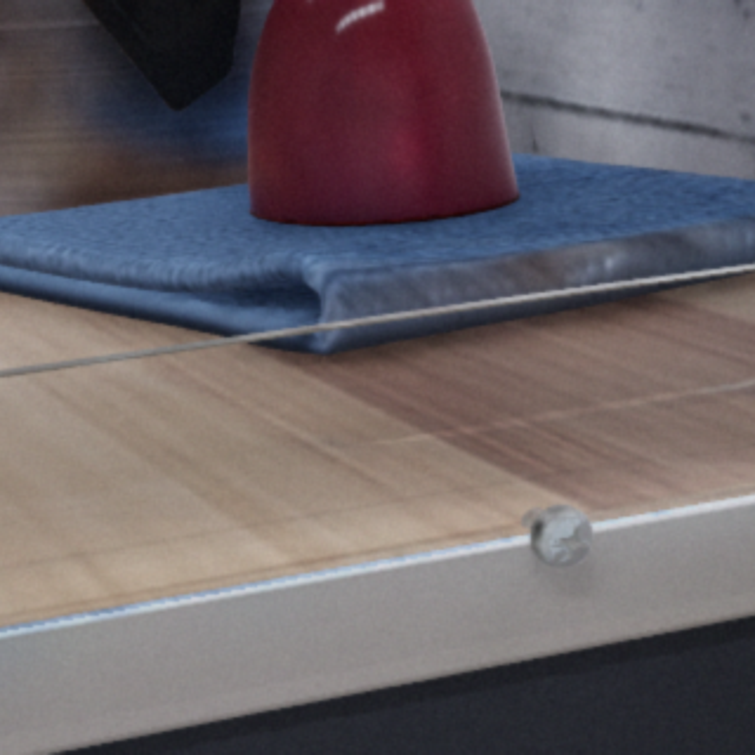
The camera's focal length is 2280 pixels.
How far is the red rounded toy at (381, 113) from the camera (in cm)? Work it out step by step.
Actual size ≈ 3.8 cm
Endpoints: (247, 113), (501, 113)
Apparent size = 501 - 247 = 254 px
Distance from the camera = focal length · actual size / apparent size = 2280 · 3.8 / 254 = 34.1 cm
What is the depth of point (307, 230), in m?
0.34
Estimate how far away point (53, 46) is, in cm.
39.0
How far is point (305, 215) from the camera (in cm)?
33.8
